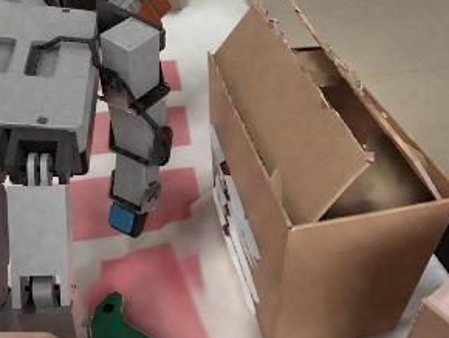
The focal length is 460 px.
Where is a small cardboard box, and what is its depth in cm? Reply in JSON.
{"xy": [358, 237], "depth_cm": 26.2}
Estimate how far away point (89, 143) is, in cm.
26.8
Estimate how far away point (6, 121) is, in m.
0.23
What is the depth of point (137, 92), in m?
0.30
